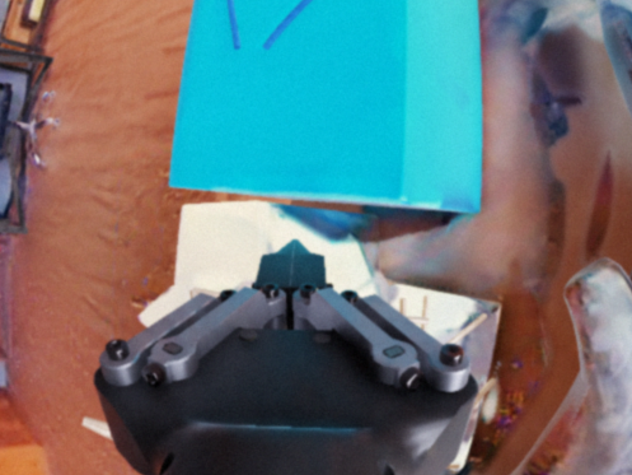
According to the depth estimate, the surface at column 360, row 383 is 9.9 cm from the camera.
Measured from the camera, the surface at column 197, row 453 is 6.7 cm away.
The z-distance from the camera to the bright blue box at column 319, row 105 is 26.6 cm.
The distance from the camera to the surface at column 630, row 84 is 23.9 cm.
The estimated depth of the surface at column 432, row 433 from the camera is 8.7 cm.
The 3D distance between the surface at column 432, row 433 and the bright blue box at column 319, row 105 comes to 22.0 cm.
